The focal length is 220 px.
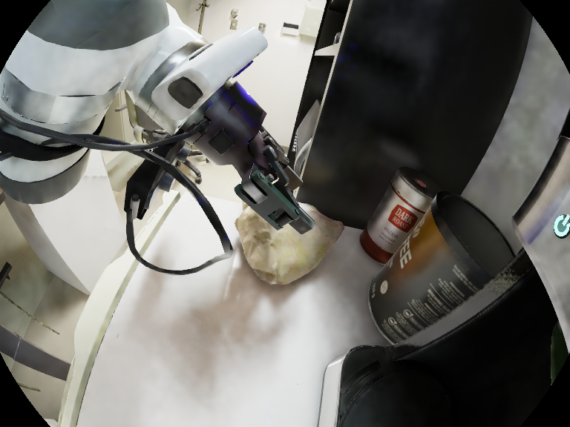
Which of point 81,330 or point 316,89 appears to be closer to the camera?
point 81,330

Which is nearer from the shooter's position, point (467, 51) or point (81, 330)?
point (81, 330)

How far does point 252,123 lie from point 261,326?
0.213 meters

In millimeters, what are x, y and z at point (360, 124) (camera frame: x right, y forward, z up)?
(109, 285, 128)

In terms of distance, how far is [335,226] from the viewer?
0.299 metres

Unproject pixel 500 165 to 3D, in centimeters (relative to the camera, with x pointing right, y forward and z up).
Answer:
(37.4, 24.1, 8.3)

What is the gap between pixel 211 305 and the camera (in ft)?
0.758

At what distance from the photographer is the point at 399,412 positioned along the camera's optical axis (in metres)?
0.127

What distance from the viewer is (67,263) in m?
0.627

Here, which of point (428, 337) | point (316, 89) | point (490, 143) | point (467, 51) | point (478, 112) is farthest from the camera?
point (316, 89)

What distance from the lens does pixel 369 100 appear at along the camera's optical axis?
0.260m

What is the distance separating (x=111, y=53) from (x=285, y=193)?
179 mm

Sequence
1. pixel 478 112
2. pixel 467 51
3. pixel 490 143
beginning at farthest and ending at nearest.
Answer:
pixel 490 143 → pixel 478 112 → pixel 467 51

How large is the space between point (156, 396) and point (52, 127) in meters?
0.239

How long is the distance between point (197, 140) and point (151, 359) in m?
0.226

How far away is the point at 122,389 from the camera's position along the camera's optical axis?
125 millimetres

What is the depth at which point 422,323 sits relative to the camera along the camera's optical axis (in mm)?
189

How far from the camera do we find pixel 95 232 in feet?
2.736

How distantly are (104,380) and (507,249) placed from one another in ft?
1.603

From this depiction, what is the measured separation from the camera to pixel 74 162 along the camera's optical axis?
0.106 metres

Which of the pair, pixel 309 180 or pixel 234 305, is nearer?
pixel 234 305

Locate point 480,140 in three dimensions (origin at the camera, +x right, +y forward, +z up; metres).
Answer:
(0.346, 0.262, 0.129)

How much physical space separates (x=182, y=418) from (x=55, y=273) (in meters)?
1.429
